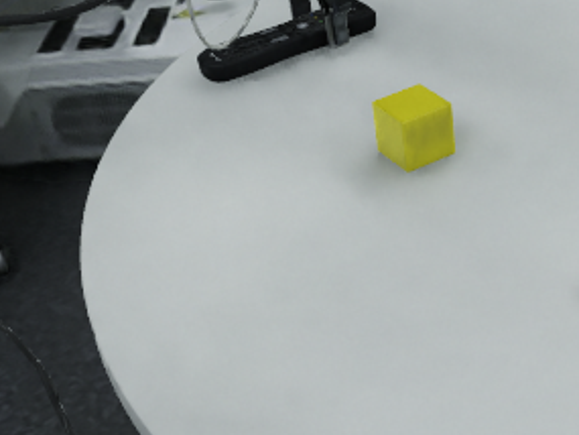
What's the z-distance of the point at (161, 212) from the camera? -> 105.2 cm
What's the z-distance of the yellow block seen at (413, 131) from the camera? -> 103.0 cm
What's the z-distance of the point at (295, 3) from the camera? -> 131.1 cm
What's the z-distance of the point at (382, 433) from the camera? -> 79.3 cm
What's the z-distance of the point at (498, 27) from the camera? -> 125.8 cm
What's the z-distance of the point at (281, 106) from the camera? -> 118.1 cm
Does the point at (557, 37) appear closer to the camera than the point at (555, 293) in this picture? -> No
